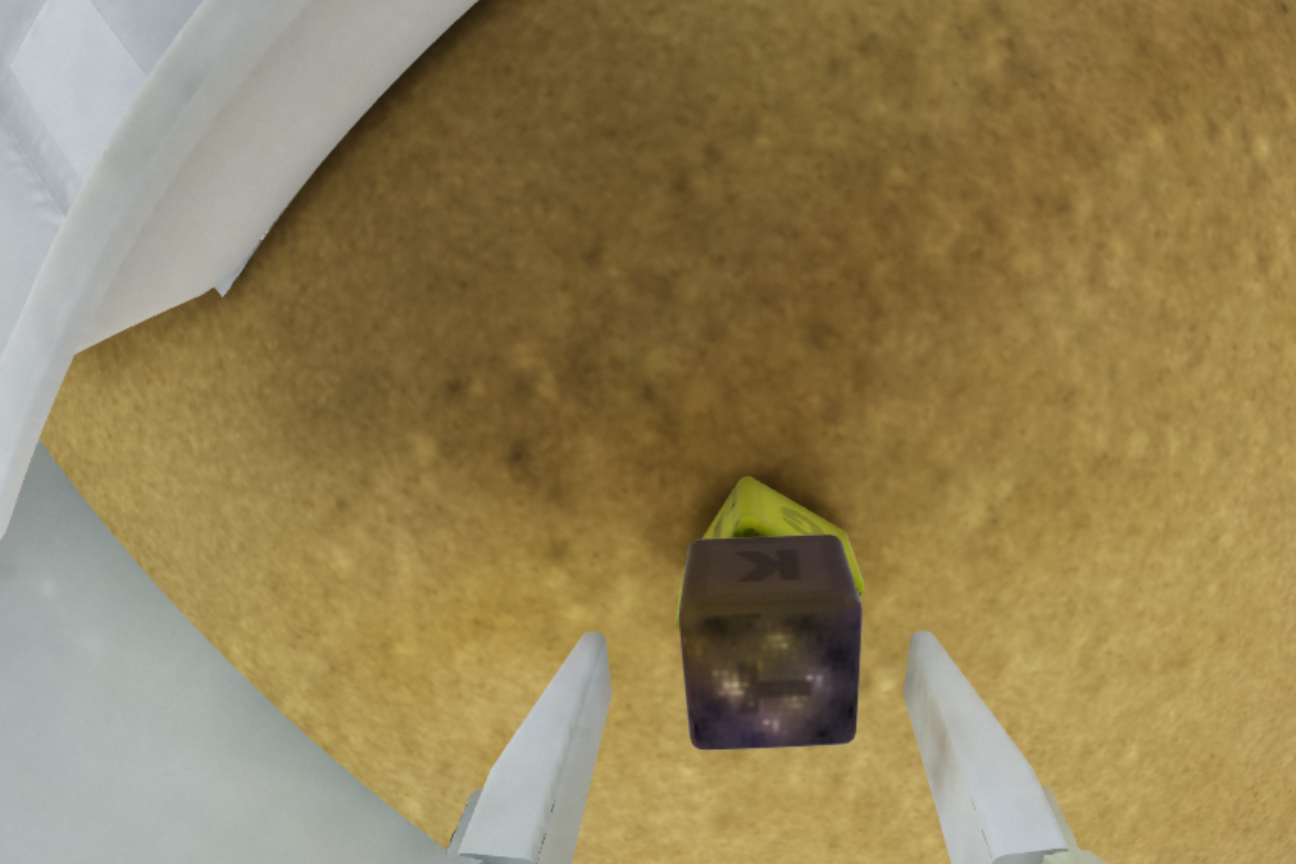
Operator: How wide does the hand have to open to take the dark purple die seen at (759, 660)? Give it in centimetres. No need to be exact. Tell me briefly.
Robot: Probably around 4 cm.
Operator: How far off is the dark purple die seen at (759, 660) from whoever took this picture? Give it in centimetres. No need to be exact. Tell me briefly.
Robot: It's 15 cm away.
